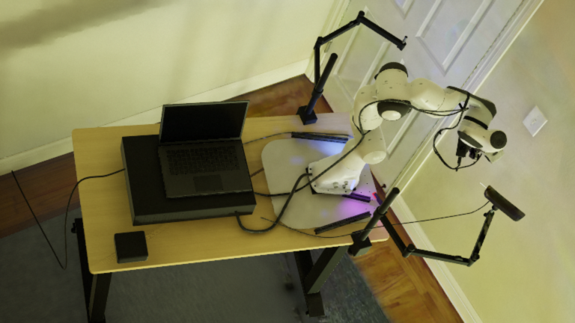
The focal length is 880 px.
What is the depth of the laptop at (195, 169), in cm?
352.0
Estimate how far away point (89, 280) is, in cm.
412.9
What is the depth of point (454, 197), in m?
4.335
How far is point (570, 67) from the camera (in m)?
3.406
